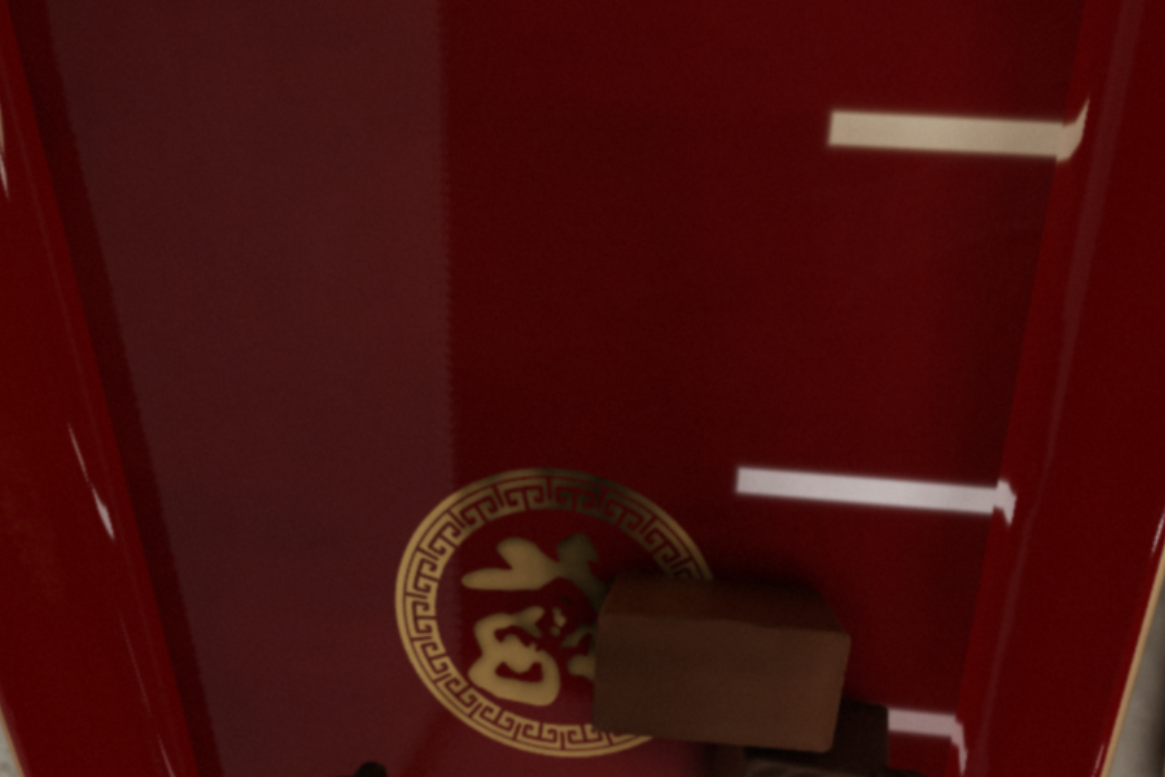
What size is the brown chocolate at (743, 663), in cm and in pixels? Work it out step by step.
Actual size ~ 3.6 cm
Edges: (595, 650), (844, 673)
Apparent size = sqrt((844 - 595)**2 + (673 - 650)**2) = 250 px
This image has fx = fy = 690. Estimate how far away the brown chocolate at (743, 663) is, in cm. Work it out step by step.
Depth = focal length * actual size / apparent size = 690 * 3.6 / 250 = 9.9 cm
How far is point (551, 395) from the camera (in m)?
0.104
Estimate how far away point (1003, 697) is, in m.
0.112
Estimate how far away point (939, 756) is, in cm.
12.0
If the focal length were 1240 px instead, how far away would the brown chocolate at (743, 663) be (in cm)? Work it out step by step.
Depth = focal length * actual size / apparent size = 1240 * 3.6 / 250 = 17.9 cm
